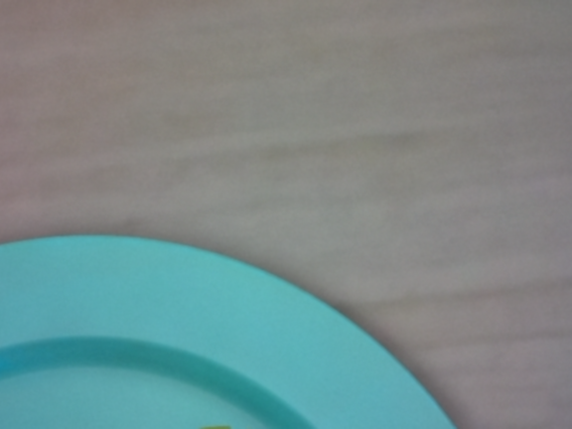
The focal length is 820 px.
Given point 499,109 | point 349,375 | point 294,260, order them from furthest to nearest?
point 499,109
point 294,260
point 349,375

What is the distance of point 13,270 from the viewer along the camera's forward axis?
0.234 meters

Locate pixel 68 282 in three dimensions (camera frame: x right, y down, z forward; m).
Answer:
(-0.063, 0.020, 0.234)

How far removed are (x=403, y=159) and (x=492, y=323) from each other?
0.059 meters

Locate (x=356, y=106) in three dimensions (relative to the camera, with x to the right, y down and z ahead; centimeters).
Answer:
(2.3, -3.6, 27.5)

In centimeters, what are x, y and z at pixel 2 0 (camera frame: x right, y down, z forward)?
(-9.9, -7.4, 28.0)

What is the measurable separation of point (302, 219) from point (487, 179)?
63mm

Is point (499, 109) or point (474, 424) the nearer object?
point (474, 424)

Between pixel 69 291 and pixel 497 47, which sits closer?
pixel 69 291

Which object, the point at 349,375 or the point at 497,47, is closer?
the point at 349,375

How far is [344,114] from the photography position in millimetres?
274

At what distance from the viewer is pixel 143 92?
0.892 ft

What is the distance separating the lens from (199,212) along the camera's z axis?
25.9cm

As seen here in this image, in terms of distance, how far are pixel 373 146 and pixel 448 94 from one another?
33mm

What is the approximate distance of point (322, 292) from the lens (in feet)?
0.830

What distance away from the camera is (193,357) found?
0.231 m

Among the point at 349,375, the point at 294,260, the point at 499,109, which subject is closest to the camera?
the point at 349,375

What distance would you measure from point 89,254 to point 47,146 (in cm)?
4.7

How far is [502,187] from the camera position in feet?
0.882

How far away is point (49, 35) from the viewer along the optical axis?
27.7 cm

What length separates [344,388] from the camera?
230 mm

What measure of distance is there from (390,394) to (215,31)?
0.447 ft

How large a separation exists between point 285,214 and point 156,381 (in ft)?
0.218
